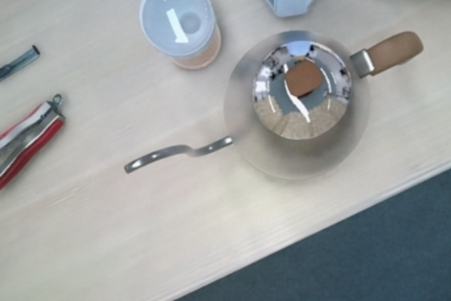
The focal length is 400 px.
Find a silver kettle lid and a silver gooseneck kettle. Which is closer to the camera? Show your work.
Silver kettle lid: at (314, 73), depth ≈ 27.4 cm
Silver gooseneck kettle: at (317, 160), depth ≈ 35.1 cm
Comparison: 27.4 < 35.1
Closer to the camera: silver kettle lid
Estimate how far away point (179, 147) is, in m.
0.33
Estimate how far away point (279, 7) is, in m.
0.43
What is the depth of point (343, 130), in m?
0.33
